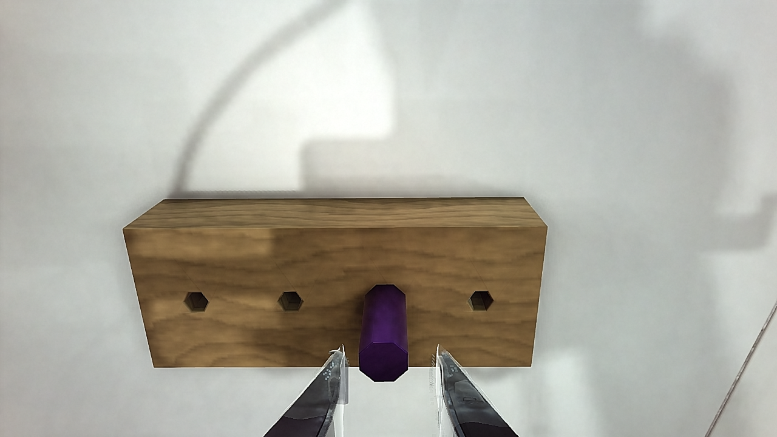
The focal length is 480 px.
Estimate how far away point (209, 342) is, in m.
0.14
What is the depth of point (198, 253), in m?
0.12
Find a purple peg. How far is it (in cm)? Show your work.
Pixel: (386, 346)
Endpoints: (360, 332), (407, 332)
Size in the image = 407 − 360 = 47 px
Real size ≈ 1.1 cm
Distance from the camera = focal length × real size / size in the image = 480 × 1.1 / 47 = 11.2 cm
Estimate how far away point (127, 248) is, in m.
0.12
